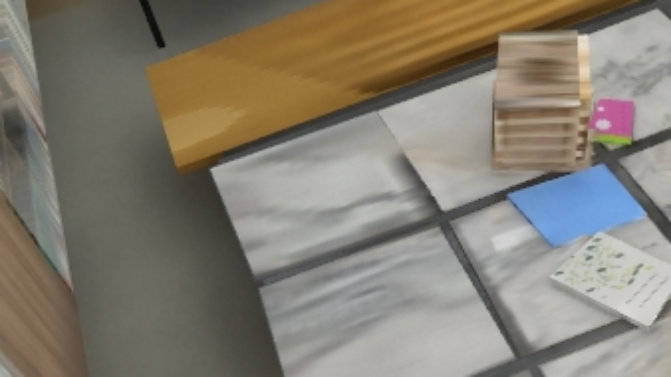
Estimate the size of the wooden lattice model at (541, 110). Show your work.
Physical size ≈ 44.0 cm
Opposite edges: (541, 31), (541, 170)
Size in pixels = 170 - 31 = 139 px
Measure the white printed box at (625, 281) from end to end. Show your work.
Physical size ≈ 28.0 cm
Opposite edges: (573, 255), (666, 301)
Size in pixels = √((666 - 573)² + (301 - 255)²) = 104 px
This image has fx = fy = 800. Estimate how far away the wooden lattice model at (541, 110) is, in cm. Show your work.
Distance = focal length × physical size / size in pixels = 800 × 44.0 / 139 = 253.2 cm
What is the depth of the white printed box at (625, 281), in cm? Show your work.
Distance = focal length × physical size / size in pixels = 800 × 28.0 / 104 = 215.4 cm
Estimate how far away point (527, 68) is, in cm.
246.1
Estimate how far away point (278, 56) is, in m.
3.22
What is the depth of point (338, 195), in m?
2.64
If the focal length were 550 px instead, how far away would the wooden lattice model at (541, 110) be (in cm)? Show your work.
Distance = focal length × physical size / size in pixels = 550 × 44.0 / 139 = 174.1 cm
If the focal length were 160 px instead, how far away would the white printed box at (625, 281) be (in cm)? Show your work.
Distance = focal length × physical size / size in pixels = 160 × 28.0 / 104 = 43.1 cm
